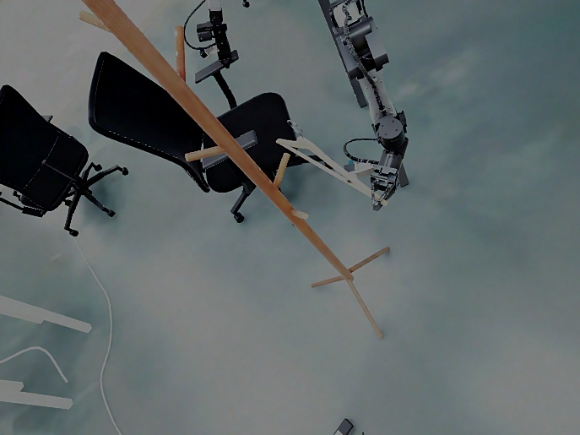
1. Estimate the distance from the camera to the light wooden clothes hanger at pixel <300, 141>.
1.00 m.
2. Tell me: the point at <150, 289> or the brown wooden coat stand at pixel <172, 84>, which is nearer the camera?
The brown wooden coat stand at pixel <172, 84>.
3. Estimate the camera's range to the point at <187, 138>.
1.91 m.
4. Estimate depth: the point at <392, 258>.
1.74 m.
